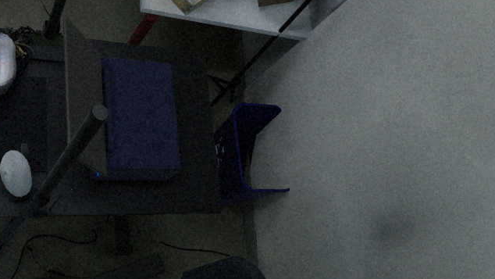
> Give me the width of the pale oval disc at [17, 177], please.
0.08m
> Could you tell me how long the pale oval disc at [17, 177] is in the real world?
0.13m
